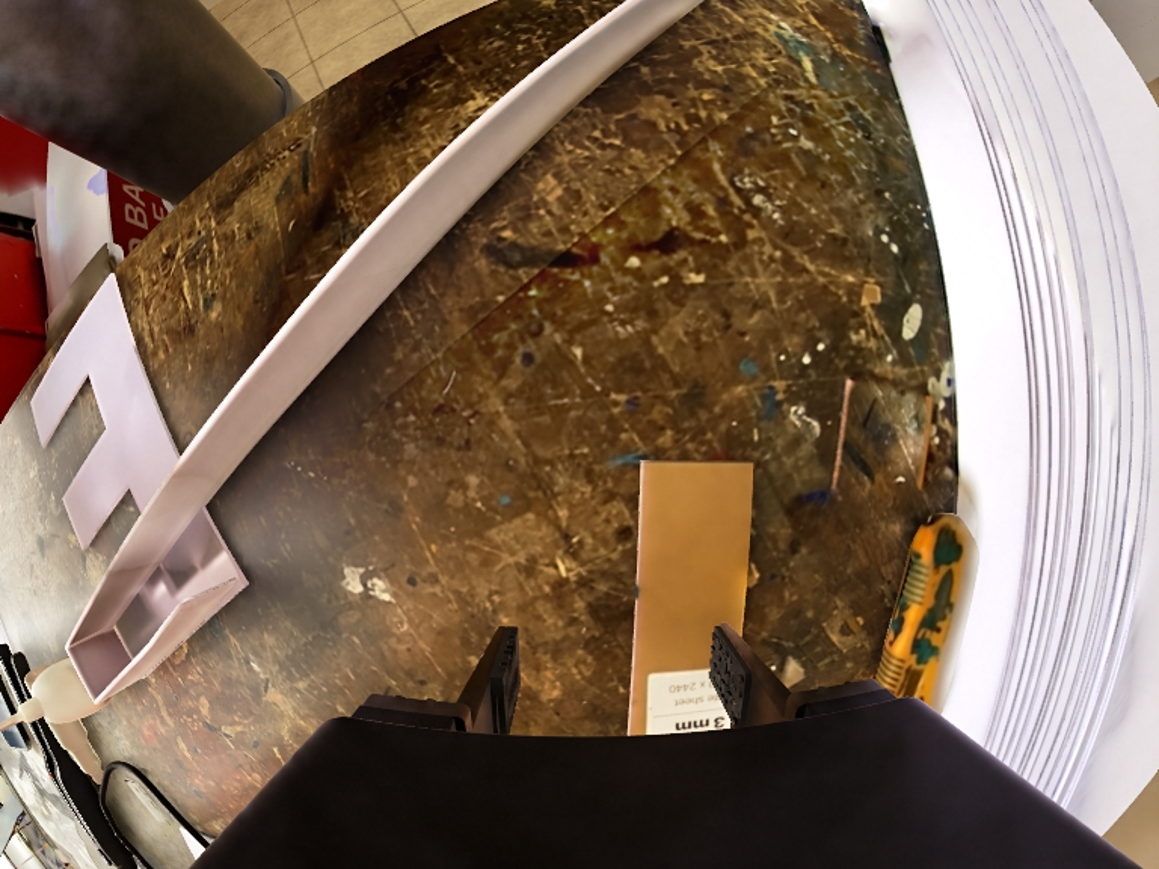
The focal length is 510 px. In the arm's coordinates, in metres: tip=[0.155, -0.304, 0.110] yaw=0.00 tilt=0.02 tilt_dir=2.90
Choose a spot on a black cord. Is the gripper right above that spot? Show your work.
Black cord: at (204, 842)
Spot straight below the gripper: (610, 619)
Gap right in the picture ~ -0.282 m
Gap up in the picture ~ -0.216 m
Picture right, in the arm's axes = (cos(yaw), sin(yaw)) = (cos(0.00), sin(0.00)) = (1.000, 0.000)
Picture up, in the arm's axes = (-sin(yaw), cos(yaw)) = (0.000, 1.000)
Move = gap right * picture right + gap up * picture up = -0.282 * (1.000, 0.000) + (-0.216) * (0.000, 1.000) = (-0.282, -0.216) m
Goal = tip + move = (0.155, -0.304) + (-0.282, -0.216) = (-0.127, -0.520) m
Distance to move = sqrt((-0.282)**2 + (-0.216)**2) = 0.355 m
Lined up (within 0.02 m)? 0.355 >= 0.02, so no
